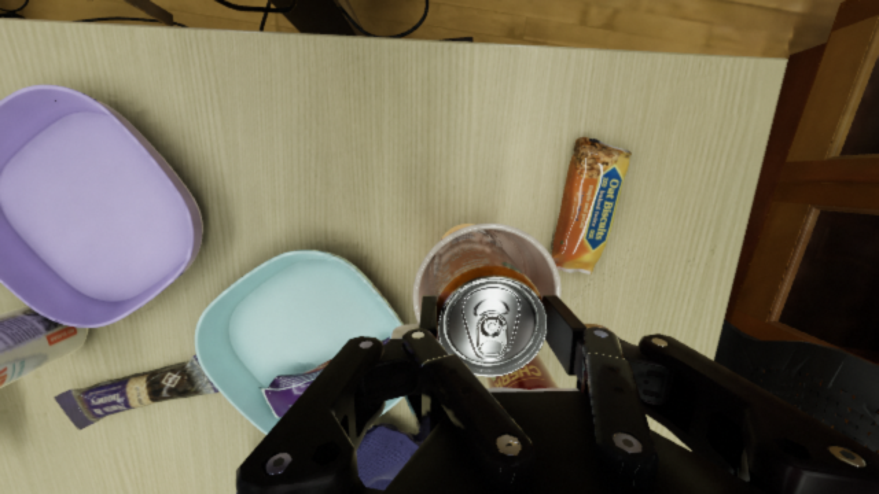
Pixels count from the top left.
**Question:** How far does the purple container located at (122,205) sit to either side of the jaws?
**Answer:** Left 313 millimetres.

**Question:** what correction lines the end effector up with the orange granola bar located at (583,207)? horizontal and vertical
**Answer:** Right 104 millimetres, then up 39 millimetres.

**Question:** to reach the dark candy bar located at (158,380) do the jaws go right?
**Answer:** No.

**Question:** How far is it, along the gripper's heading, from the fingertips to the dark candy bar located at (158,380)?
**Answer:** Approximately 126 millimetres.

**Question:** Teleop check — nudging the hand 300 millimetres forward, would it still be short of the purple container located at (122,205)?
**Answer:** No.

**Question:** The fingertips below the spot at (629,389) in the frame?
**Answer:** No.

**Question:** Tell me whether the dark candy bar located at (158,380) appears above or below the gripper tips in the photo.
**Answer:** Below.

